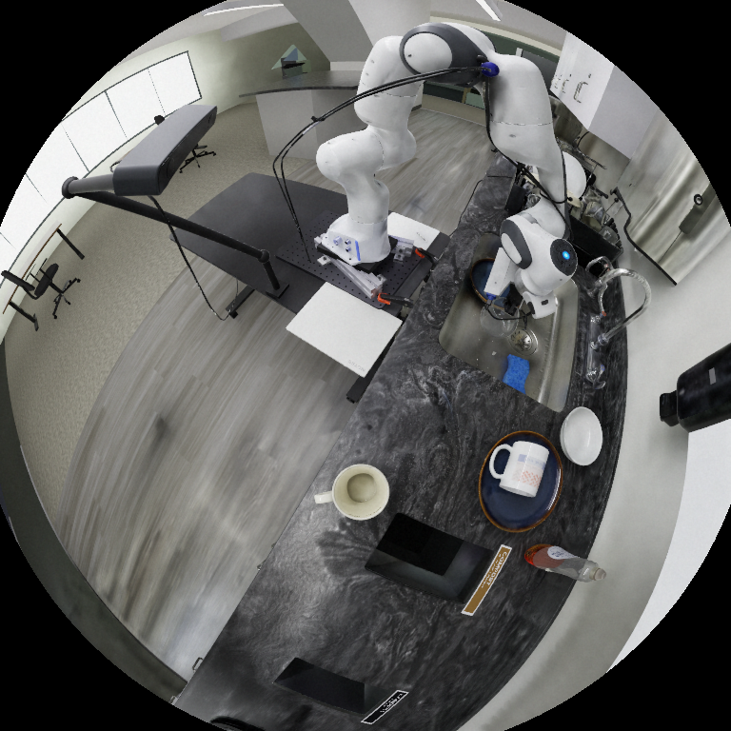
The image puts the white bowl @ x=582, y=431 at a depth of 517 mm.
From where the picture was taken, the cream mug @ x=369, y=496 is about 483 mm away.
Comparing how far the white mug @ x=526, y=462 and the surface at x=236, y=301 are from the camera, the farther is the surface at x=236, y=301.
